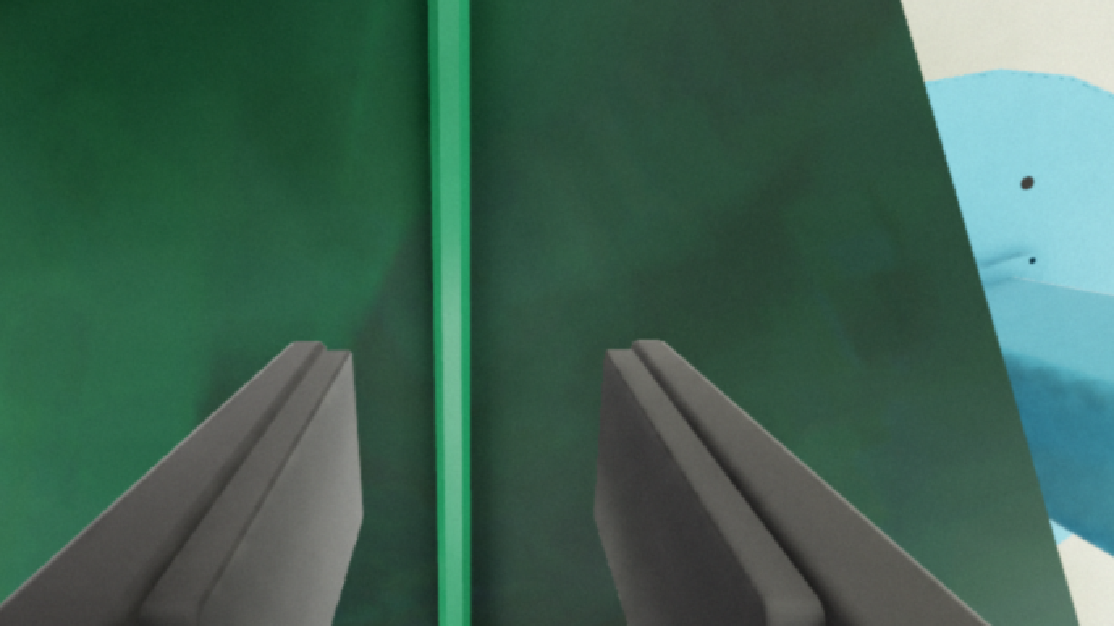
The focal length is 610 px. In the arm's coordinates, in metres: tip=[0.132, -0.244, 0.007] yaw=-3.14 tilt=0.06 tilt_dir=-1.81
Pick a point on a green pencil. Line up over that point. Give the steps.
Green pencil: at (455, 21)
Where the gripper would land: (473, 329)
Gap right in the image ≈ -0.003 m
Gap up in the image ≈ 0.056 m
Image right, in the arm's axes = (cos(yaw), sin(yaw)) = (cos(-3.14), sin(-3.14)) = (-1.000, -0.002)
Image up, in the arm's axes = (-sin(yaw), cos(yaw)) = (0.002, -1.000)
Move = gap right * image right + gap up * image up = -0.003 * (-1.000, -0.002) + 0.056 * (0.002, -1.000) = (0.003, -0.056) m
Target = tip + move = (0.132, -0.244) + (0.003, -0.056) = (0.135, -0.300) m
Distance to move = sqrt(0.003^2 + (-0.056)^2) = 0.056 m
Lined up before moving (within 0.02 m)? 0.056 >= 0.02, so no
